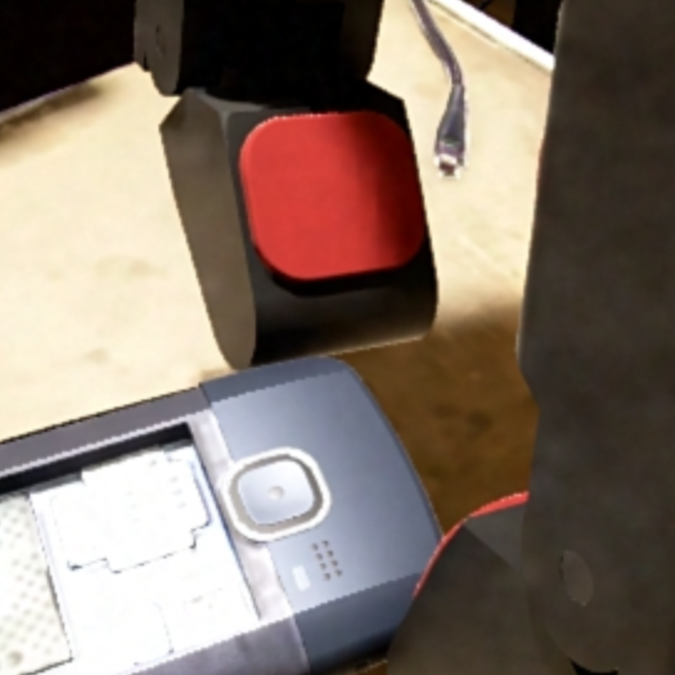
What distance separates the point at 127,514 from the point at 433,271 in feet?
0.238

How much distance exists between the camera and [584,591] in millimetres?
128

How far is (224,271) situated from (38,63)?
60.5 cm

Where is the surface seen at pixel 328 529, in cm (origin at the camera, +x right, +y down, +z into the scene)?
(-0.1, 3.1, 18.8)

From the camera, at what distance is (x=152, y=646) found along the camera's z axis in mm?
181

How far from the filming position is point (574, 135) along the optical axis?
11.6 centimetres

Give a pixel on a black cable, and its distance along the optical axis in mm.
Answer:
(452, 150), 359 mm

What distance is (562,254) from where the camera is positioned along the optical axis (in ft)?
0.399

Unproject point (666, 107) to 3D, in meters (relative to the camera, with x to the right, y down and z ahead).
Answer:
(0.030, -0.021, 0.104)

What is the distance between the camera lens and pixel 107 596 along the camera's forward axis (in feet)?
0.613

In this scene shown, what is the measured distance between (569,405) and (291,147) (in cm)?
10.0

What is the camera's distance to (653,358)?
0.111 metres

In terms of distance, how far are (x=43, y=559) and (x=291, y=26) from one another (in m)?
0.108

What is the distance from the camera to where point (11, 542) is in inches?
7.55

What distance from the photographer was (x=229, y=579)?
0.620 ft
